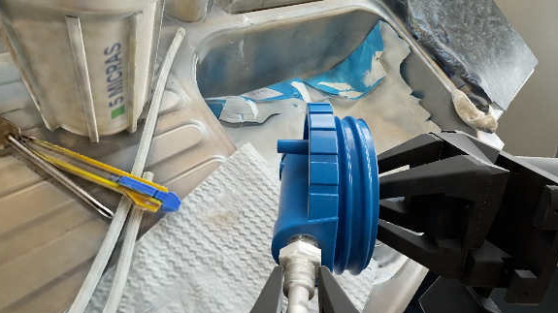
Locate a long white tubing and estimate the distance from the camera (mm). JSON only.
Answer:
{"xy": [114, 303], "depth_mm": 221}

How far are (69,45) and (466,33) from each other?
3.170 ft

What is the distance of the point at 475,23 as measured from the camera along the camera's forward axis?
87.6cm

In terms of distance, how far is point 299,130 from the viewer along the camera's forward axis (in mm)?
601

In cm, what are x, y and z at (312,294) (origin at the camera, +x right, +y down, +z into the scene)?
(1.3, 5.2, 11.0)

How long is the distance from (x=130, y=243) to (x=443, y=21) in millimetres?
910

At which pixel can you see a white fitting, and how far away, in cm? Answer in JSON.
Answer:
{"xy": [296, 286], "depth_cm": 10.9}

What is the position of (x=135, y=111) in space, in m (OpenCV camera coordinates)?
(-0.124, -0.039, 0.257)

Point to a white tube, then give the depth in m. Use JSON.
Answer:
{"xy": [100, 259], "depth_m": 0.224}

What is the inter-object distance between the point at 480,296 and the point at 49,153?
1.115 ft

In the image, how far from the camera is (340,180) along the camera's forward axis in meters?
0.136

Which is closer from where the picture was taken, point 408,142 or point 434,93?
point 408,142

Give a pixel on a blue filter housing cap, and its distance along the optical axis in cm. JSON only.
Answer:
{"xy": [334, 212], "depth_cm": 12.4}

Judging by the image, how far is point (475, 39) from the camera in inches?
32.39

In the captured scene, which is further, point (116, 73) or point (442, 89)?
point (442, 89)

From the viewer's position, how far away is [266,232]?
300 mm

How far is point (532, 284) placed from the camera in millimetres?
133

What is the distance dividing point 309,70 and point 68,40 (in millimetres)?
589

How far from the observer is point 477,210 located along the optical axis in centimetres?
14.1

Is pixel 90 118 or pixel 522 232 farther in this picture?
pixel 90 118

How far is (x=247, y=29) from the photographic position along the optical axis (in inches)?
16.83
